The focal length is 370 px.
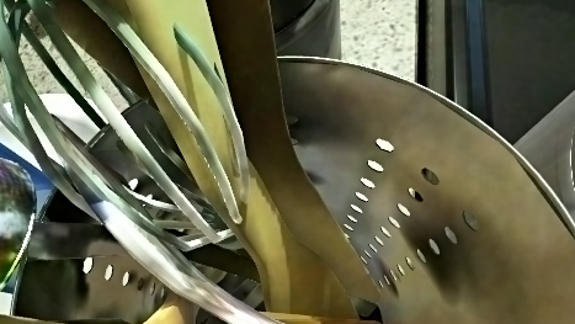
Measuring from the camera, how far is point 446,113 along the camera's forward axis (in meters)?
0.096

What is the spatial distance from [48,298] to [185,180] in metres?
0.070

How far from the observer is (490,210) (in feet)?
0.339

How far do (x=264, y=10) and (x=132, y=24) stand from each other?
38 mm

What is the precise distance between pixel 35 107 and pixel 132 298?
0.361ft

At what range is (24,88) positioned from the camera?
2.03 inches

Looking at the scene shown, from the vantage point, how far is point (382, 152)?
127 millimetres

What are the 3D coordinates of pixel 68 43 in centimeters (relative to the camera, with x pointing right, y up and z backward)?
(-3.7, 2.0, -5.4)

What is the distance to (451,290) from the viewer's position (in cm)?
13.7

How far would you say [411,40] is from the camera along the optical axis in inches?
13.21

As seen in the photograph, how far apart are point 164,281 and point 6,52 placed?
0.183 feet

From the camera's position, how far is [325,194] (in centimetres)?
18.0

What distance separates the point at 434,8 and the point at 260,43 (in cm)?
24.9

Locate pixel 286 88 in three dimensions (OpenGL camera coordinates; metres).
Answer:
(-0.004, 0.021, -0.112)

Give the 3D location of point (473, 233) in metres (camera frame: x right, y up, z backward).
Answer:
(0.046, -0.020, -0.115)

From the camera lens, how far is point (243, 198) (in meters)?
0.110

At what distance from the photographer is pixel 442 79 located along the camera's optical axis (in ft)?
0.850
